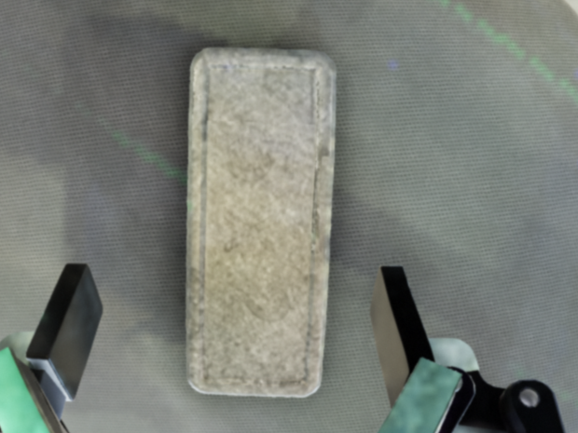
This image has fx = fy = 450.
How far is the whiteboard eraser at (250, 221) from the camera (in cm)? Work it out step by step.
Real size ≈ 5.0 cm
Endpoints: (187, 220), (330, 224)
Size in pixels = √((330 − 187)² + (224 − 220)²) = 143 px
Distance from the camera = focal length × real size ÷ size in pixels = 450 × 5.0 ÷ 143 = 15.7 cm
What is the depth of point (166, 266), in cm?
18.6
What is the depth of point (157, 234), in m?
0.185
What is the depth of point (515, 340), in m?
0.178
